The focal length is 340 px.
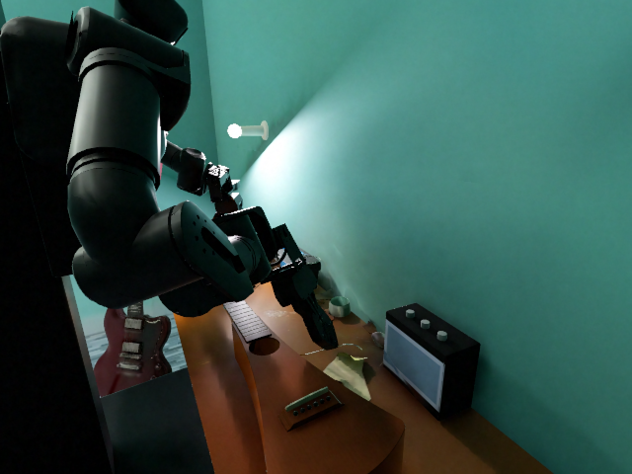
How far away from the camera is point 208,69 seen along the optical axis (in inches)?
75.36

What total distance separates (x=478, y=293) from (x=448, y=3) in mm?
484

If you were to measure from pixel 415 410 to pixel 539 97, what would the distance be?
1.775 ft

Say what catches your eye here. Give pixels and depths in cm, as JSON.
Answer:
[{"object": "black box", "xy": [437, 383], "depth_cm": 58.5}]

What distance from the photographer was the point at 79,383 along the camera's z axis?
0.688 meters

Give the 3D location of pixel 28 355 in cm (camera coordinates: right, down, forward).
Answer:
(-52.5, 21.7, 63.0)

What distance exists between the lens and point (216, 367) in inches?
29.34

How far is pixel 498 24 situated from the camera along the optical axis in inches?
19.52

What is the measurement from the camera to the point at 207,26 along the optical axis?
1.800 m

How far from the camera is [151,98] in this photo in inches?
16.02

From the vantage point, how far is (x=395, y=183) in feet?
2.423

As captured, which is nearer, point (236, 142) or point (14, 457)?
point (14, 457)

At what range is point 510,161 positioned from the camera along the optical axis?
51.3 centimetres

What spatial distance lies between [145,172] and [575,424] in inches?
25.65

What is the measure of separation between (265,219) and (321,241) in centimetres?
46.4

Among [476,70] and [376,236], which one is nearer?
[476,70]

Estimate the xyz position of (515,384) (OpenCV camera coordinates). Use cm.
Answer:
(32.7, 24.1, 56.4)

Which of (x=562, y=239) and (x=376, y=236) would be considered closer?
(x=562, y=239)
